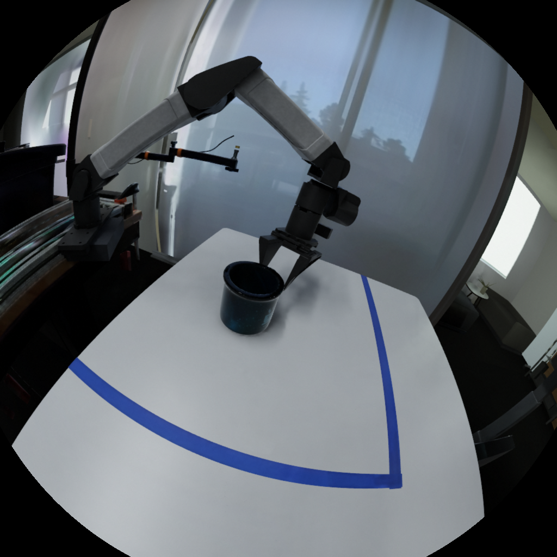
Q1. The spot at pixel (416, 299): less than 100 centimeters from camera? Write 1 for yes and 0 for no.
A1. 1

Q2. Let me know the depth of the spot at pixel (183, 420). Report lengths in cm.
A2. 21.5

Q3. i need the depth for the spot at pixel (384, 477)
Report lengths in cm.
A3. 19.2

